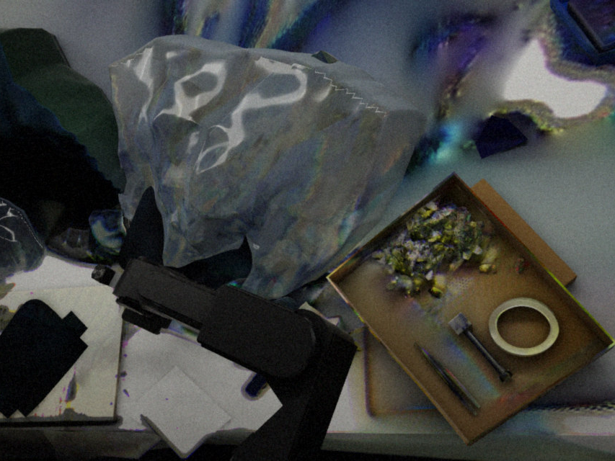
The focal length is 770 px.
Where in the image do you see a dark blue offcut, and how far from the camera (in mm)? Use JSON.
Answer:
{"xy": [492, 136], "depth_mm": 1332}

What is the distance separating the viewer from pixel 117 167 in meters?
1.373

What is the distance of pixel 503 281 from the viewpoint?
1212 mm

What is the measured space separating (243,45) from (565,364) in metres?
0.833

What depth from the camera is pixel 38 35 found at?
4.906ft

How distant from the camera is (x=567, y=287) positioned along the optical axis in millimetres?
1222

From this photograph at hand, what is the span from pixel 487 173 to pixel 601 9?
0.360 metres

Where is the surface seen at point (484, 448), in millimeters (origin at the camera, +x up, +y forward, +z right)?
(-340, 1202, 275)

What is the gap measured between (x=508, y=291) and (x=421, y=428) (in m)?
0.252

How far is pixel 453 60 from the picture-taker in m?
1.402

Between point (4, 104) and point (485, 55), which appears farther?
point (485, 55)

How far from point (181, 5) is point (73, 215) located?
18.82 inches

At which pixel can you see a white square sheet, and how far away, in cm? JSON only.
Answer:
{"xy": [183, 402], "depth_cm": 127.0}

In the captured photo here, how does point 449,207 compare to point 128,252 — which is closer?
point 449,207

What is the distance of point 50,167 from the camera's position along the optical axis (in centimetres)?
138.9

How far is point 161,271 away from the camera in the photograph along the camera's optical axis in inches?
42.81

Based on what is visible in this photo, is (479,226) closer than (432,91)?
Yes

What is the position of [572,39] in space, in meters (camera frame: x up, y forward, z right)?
(0.340, 1.372, 0.471)

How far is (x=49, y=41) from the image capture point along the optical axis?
152.4 cm
